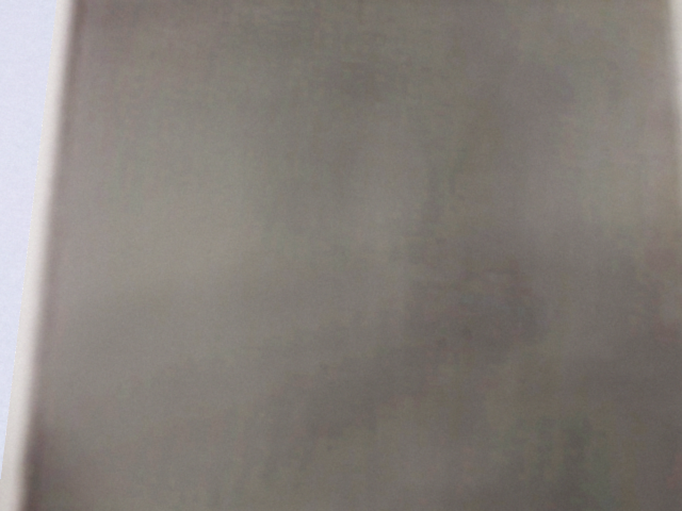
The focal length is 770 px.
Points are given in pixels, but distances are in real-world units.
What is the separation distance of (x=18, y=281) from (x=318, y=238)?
24.9 centimetres

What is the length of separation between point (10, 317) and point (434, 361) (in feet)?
0.85

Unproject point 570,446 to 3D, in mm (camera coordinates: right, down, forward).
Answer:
(25, 21, 83)

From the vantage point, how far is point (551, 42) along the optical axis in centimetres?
9.4

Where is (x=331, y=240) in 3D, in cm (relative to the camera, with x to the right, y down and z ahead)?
(-0.1, -0.2, 8.8)

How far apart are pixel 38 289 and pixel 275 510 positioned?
36 mm

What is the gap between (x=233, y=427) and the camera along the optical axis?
8.4cm

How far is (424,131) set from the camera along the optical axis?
9.1 cm

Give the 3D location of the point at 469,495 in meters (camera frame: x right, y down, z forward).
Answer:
(0.014, 0.025, 0.082)

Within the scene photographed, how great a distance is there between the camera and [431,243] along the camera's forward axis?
0.289 ft

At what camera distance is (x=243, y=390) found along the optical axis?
85 mm

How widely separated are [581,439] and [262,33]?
6.0 centimetres

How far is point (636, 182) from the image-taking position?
0.09 metres

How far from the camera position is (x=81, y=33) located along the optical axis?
3.73 inches

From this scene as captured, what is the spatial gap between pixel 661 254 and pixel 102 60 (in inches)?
2.75

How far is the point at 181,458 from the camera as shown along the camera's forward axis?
8.3 centimetres

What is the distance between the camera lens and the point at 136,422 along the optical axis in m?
0.08
